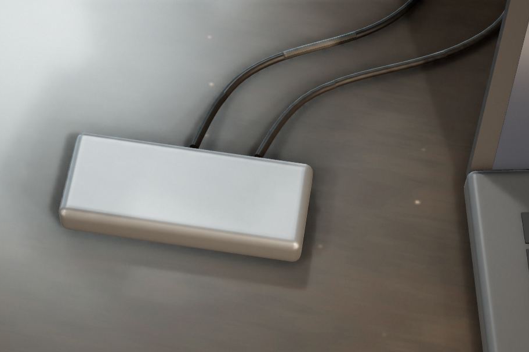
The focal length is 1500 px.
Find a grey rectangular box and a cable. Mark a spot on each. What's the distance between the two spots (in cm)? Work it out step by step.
Grey rectangular box: at (270, 191), depth ~ 67.7 cm
Cable: at (362, 32), depth ~ 73.5 cm
Gap in the image plane ~ 9.1 cm
Depth gap = 73.5 - 67.7 = 5.8 cm
Straight-line distance = sqrt(gap in the image plane**2 + depth gap**2) = sqrt(9.1**2 + 5.8**2) = 10.8 cm
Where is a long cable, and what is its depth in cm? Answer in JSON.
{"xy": [318, 90], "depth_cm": 71.8}
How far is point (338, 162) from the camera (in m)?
0.705
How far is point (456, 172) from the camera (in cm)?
70.5
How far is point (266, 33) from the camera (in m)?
0.738
